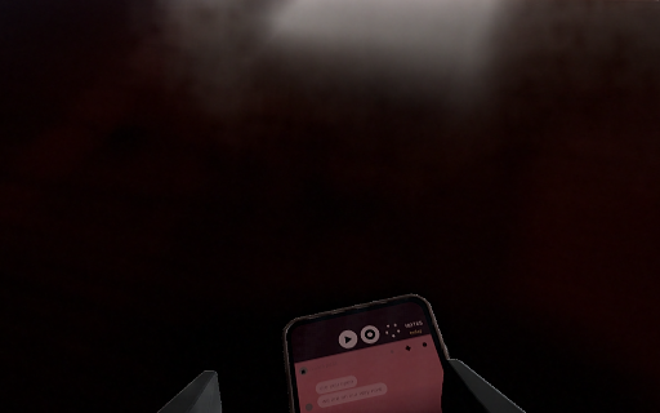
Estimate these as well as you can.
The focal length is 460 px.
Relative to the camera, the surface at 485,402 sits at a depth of 8.1 cm.
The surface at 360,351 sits 21.8 cm from the camera.
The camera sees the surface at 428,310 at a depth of 22.8 cm.
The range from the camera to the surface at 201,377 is 10.1 cm.
